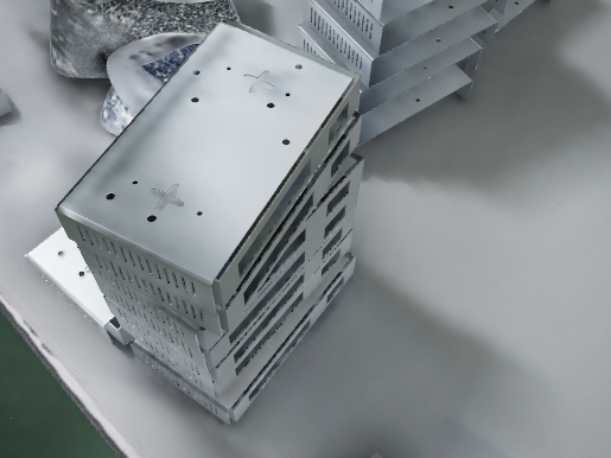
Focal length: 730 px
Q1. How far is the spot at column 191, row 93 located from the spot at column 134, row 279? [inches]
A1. 3.7 inches.

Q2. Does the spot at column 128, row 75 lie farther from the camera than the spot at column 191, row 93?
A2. Yes.

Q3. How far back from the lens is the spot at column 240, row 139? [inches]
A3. 13.7 inches.

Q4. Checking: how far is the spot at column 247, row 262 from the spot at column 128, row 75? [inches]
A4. 11.5 inches.

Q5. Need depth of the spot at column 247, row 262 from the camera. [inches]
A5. 13.6 inches.

